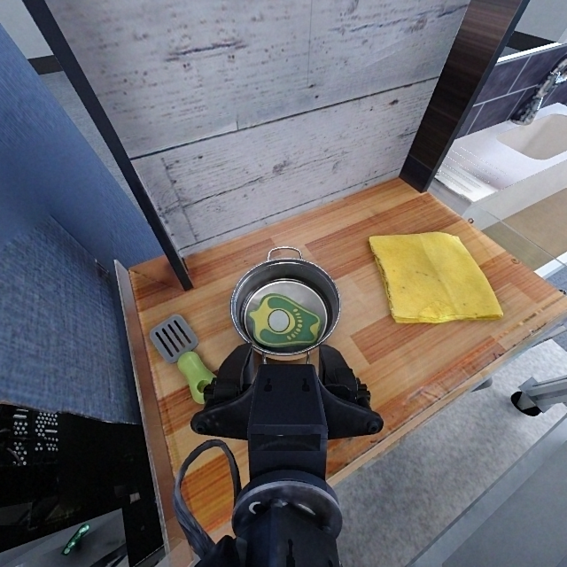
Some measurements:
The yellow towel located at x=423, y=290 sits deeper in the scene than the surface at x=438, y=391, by forty-nine millimetres.
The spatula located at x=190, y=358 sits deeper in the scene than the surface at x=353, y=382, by seventy millimetres.
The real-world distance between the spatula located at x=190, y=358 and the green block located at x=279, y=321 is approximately eighty-two millimetres.
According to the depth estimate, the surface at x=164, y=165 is two hundred eleven millimetres from the camera.
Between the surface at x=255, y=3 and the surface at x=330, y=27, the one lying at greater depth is the surface at x=330, y=27.
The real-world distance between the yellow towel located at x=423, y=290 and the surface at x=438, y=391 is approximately ninety-eight millimetres.
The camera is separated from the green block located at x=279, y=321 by two hundred twenty-five millimetres.
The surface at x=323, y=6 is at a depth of one hundred eighty-one millimetres.
